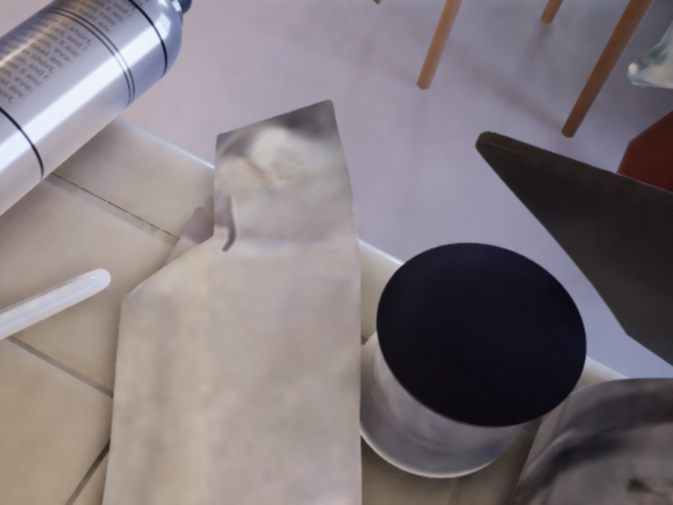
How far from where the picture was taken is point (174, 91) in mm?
1561

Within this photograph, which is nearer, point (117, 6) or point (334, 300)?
point (334, 300)

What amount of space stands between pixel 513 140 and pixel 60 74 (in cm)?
16.6

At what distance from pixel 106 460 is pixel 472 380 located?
127 mm

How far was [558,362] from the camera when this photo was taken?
8.84 inches

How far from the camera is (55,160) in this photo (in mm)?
286

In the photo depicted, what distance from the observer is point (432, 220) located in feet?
4.93

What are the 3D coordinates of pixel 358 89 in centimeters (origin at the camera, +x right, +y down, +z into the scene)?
(4.6, -34.8, 165.6)

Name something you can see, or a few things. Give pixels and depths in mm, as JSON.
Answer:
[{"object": "dark grey flat panel", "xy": [605, 219], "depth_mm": 224}, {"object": "cylinder", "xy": [457, 361], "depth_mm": 218}, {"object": "white plastic clothes hanger", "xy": [87, 283], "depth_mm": 250}]

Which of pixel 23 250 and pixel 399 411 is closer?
pixel 399 411

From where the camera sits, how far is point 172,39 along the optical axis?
0.32 metres

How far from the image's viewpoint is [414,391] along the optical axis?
215 millimetres

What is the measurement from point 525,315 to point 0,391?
0.18 m

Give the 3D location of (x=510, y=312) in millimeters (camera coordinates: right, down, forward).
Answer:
(51, 18, 229)

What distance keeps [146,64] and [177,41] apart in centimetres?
2.0

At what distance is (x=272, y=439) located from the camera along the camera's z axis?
0.24 metres

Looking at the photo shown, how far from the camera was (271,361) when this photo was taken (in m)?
0.26

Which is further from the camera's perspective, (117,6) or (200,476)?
(117,6)
